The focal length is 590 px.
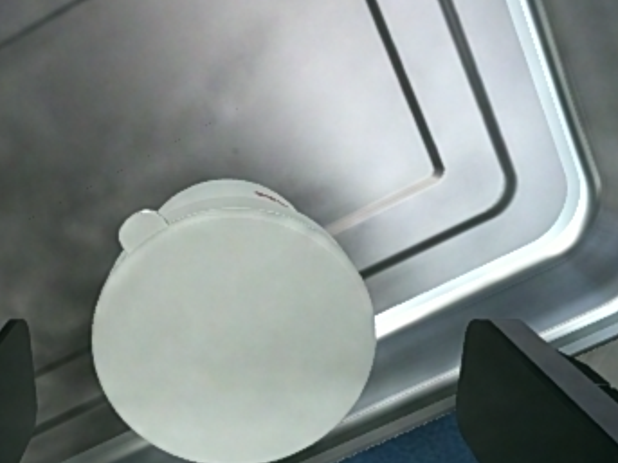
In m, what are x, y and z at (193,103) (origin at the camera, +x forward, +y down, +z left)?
(0.142, -0.031, 0.029)

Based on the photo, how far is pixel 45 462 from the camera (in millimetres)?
162

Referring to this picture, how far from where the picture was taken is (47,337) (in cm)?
15.2

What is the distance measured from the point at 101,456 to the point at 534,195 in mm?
141

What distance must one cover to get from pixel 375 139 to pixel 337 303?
0.191 feet

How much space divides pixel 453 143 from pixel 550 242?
0.040 m

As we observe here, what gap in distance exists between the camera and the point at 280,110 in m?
0.147

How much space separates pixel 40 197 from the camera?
0.142 m

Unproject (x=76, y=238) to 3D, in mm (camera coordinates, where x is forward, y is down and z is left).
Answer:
(146, 2, 61)

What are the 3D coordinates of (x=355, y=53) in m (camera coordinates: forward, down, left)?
(0.146, -0.043, -0.010)

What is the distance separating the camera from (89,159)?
0.141m

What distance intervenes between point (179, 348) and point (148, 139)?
60 mm

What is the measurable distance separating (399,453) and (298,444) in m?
0.077

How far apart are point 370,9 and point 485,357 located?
8.7 cm

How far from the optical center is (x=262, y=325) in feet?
0.351

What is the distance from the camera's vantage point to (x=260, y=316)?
0.106 meters

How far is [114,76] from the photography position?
0.137 m

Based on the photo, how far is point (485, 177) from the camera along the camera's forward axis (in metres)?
0.160
